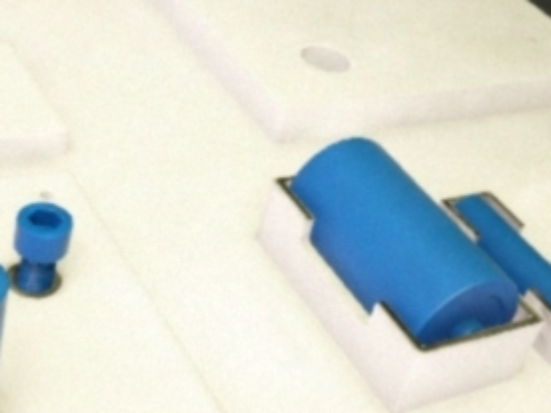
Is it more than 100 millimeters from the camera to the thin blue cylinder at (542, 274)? yes
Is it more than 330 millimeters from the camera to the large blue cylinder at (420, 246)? no
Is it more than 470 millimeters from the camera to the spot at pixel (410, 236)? no
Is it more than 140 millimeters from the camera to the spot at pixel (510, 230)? yes
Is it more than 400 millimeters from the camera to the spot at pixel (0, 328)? no
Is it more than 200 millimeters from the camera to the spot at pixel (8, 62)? yes
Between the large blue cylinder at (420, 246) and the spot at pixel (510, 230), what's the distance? 55 millimeters
